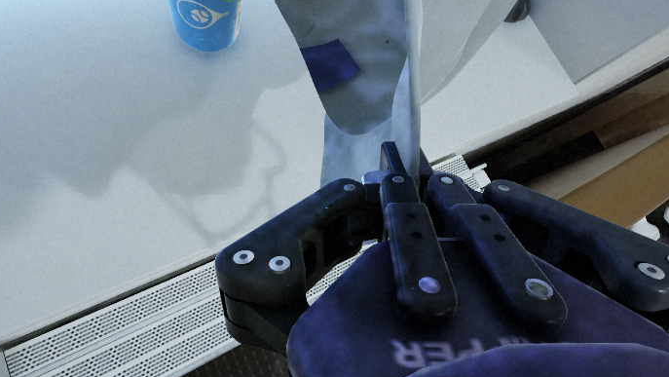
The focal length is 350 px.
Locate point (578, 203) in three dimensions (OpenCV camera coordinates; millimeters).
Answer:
(419, 25, 617)

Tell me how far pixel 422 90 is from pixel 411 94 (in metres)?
0.082

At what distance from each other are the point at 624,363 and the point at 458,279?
0.047m

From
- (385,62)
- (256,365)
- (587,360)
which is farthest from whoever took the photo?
(256,365)

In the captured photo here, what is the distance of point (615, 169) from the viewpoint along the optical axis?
67.3 cm

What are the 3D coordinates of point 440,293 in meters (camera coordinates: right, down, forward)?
(0.022, 0.022, 0.076)

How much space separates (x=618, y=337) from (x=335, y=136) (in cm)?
22.1

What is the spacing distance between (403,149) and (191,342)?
0.443m

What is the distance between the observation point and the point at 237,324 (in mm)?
96

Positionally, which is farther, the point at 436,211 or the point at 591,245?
the point at 436,211

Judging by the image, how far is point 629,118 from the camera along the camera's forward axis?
1056mm

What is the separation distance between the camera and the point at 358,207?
120mm

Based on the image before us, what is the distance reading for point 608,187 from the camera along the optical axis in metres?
0.650

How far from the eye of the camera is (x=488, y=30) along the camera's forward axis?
0.209 metres

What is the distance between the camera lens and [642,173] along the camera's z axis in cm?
68.9

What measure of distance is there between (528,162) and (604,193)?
3.304ft

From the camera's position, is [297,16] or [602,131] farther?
[602,131]

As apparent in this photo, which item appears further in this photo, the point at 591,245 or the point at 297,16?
the point at 297,16

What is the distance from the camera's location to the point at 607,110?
1091mm

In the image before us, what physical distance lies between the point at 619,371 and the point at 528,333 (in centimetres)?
3.7

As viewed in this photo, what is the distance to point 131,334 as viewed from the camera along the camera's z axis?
44.5cm

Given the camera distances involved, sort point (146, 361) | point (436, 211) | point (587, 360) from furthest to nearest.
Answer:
1. point (146, 361)
2. point (436, 211)
3. point (587, 360)

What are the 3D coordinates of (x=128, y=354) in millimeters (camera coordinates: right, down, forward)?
(-256, 205, 437)
